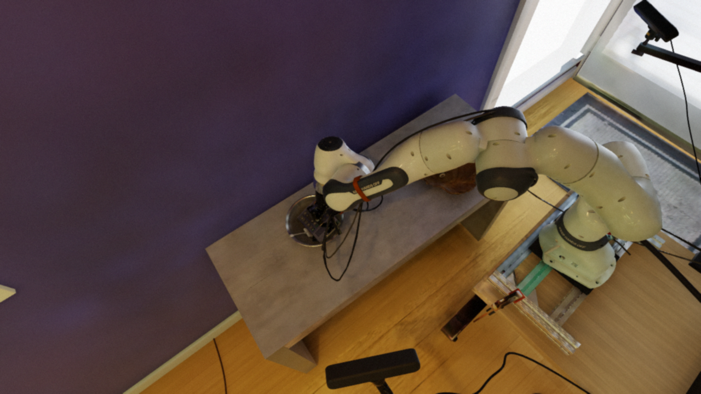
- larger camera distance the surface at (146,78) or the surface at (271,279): surface at (271,279)
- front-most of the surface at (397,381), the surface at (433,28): surface at (433,28)
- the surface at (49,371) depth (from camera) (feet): 4.0
